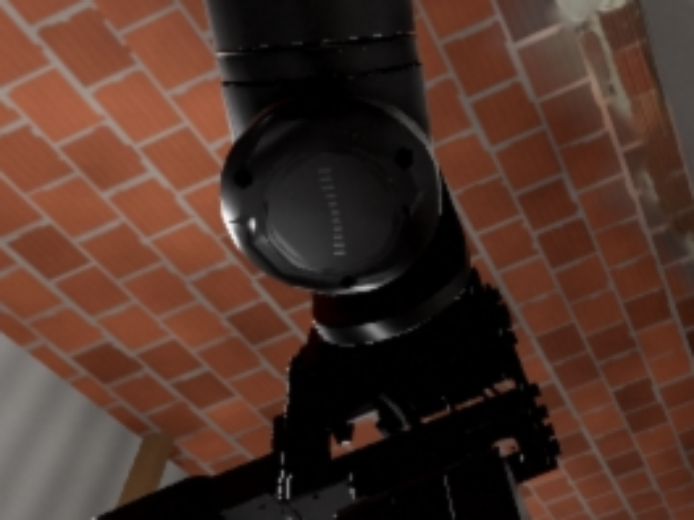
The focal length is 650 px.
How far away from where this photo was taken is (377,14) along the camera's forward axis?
227 millimetres

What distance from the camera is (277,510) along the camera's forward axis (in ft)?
0.851

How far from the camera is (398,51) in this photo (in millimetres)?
236

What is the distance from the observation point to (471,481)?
0.637ft

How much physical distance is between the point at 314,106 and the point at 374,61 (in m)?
0.031

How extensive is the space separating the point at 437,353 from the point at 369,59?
4.89 inches

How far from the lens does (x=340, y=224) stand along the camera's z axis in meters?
0.227

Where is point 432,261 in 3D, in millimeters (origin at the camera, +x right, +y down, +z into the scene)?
(42, 1, 293)

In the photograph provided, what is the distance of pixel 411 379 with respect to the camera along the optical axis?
28.3 cm

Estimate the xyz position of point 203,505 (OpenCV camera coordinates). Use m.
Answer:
(-0.045, 0.088, 0.262)

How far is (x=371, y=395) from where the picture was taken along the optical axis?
0.287 meters

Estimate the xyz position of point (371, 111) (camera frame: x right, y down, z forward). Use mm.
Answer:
(11, -49, 218)

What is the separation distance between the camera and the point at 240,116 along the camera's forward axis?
0.247m

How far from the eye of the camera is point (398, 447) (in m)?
0.240
